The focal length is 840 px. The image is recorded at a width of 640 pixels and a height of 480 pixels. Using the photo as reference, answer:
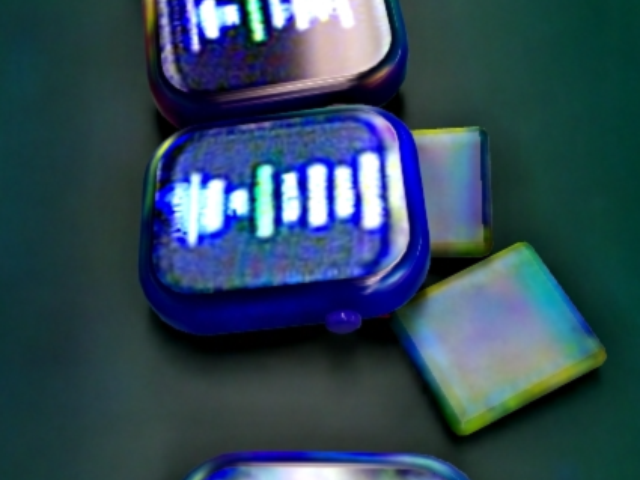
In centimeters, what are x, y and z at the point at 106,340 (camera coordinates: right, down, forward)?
(-3.9, 1.8, 15.2)

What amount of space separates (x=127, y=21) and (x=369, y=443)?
0.341ft

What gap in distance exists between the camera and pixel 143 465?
0.468 ft

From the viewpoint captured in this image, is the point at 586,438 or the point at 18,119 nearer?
the point at 586,438

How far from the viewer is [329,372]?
0.150 meters

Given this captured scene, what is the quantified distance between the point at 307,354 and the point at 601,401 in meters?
0.052

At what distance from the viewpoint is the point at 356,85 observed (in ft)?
0.514

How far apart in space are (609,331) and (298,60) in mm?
76

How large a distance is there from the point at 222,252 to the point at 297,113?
3.1 centimetres

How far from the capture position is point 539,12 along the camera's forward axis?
7.29 inches

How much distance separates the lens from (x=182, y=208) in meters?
0.148

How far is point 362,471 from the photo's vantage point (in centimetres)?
13.0

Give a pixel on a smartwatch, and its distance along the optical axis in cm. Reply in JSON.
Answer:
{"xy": [225, 32], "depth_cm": 16.2}

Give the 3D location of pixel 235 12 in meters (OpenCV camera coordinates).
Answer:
(-0.016, -0.044, 0.164)

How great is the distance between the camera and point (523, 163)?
0.553ft

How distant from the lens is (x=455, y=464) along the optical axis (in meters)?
0.143
